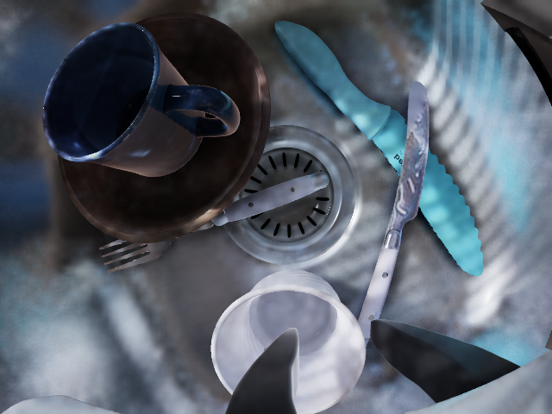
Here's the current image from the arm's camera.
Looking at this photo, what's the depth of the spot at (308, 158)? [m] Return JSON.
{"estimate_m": 0.227}

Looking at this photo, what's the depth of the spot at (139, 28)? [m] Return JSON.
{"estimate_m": 0.114}

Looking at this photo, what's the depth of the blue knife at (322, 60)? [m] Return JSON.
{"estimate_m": 0.192}

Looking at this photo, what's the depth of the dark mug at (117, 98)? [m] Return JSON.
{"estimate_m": 0.186}

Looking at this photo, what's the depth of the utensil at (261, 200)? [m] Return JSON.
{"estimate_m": 0.210}

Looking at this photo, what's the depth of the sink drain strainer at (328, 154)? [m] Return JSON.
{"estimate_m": 0.212}

